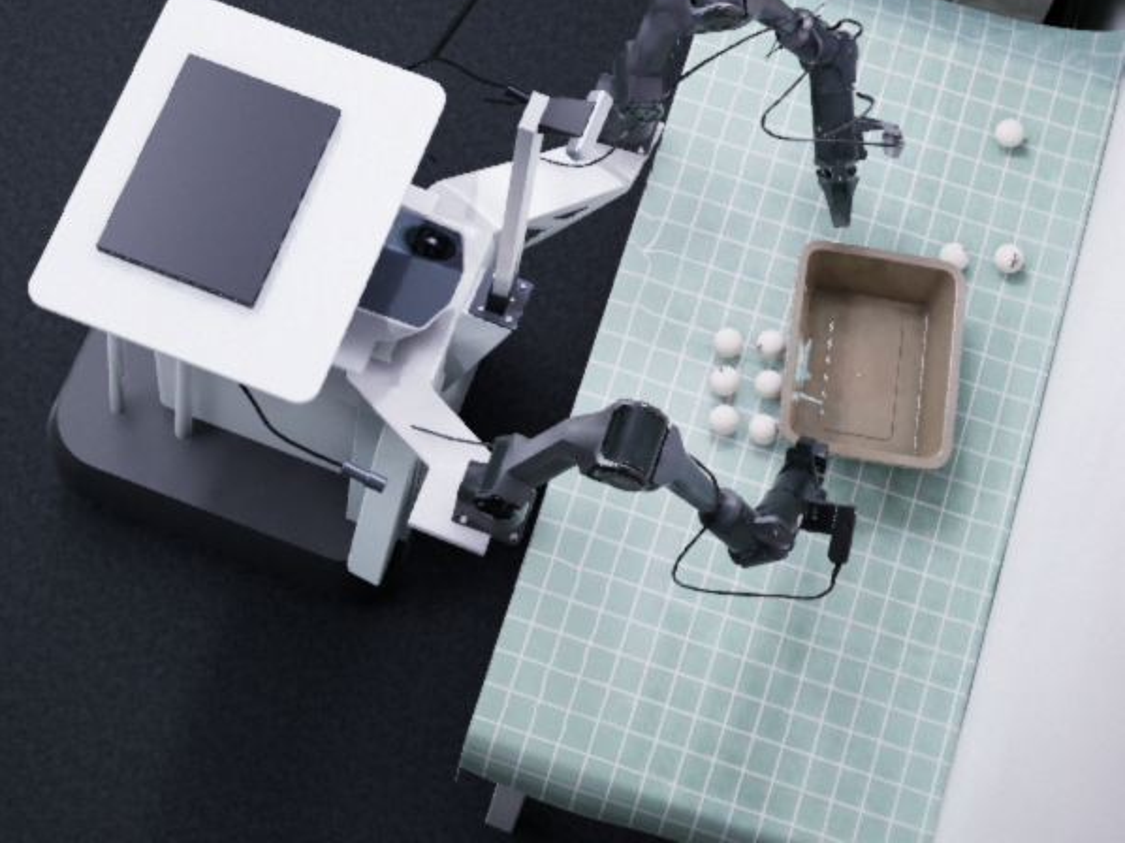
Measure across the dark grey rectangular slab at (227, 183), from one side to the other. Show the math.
True span ≈ 23.2 cm
Opposite edges: (143, 145), (295, 214)
Apparent span = √((295 - 143)² + (214 - 145)²) = 167 px
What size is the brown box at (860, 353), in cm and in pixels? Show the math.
True span ≈ 23.6 cm
Opposite edges: (786, 345), (961, 365)
Apparent span = √((961 - 786)² + (365 - 345)²) = 176 px
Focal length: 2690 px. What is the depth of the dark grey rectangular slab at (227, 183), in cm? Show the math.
Depth = focal length · true span / apparent span = 2690 · 23.2 / 167 = 373.7 cm
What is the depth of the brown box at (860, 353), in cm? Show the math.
Depth = focal length · true span / apparent span = 2690 · 23.6 / 176 = 360.7 cm
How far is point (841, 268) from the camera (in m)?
3.704
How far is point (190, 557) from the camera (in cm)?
432.3
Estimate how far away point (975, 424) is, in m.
3.682
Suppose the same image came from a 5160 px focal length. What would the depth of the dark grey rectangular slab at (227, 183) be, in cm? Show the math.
Depth = focal length · true span / apparent span = 5160 · 23.2 / 167 = 716.8 cm
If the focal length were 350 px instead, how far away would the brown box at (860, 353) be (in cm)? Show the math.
Depth = focal length · true span / apparent span = 350 · 23.6 / 176 = 46.9 cm
